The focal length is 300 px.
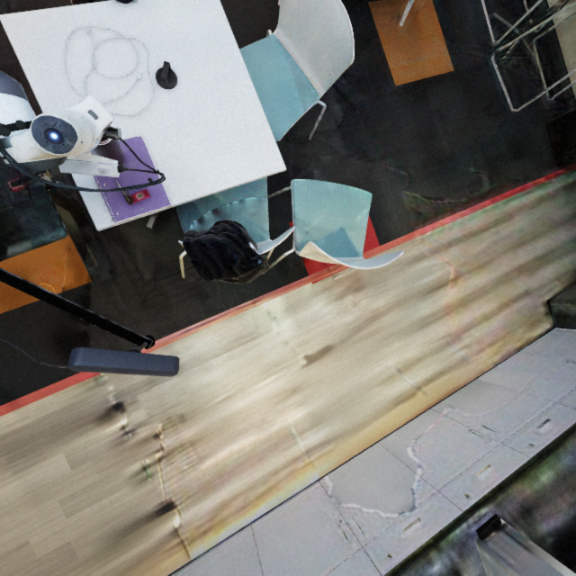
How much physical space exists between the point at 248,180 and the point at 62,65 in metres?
0.730

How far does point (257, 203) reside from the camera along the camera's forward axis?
1.503 metres

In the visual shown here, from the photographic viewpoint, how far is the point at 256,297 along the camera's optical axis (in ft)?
6.486

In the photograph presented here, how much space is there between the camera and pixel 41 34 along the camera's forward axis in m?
1.039

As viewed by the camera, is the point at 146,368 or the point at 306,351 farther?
the point at 306,351

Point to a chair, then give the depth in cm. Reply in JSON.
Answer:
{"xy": [337, 216], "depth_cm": 163.0}

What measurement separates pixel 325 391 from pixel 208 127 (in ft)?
5.656

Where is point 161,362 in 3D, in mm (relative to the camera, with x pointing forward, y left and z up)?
(555, 231, -135)

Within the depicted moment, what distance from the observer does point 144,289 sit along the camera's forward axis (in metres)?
1.784

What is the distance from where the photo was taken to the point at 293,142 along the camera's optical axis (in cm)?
207.1

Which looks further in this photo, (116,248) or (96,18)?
(116,248)

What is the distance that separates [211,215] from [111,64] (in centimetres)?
63.9

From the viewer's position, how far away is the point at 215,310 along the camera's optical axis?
1.899m

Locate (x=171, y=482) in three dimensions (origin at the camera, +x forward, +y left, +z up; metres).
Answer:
(1.807, 0.692, -1.157)

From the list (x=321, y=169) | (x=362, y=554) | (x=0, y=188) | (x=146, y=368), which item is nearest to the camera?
(x=146, y=368)

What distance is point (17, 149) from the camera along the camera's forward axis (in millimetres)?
605

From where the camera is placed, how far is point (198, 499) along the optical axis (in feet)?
6.066

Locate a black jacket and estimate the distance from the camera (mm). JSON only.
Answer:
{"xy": [219, 255], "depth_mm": 988}

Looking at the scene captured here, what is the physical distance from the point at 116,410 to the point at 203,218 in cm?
121.6
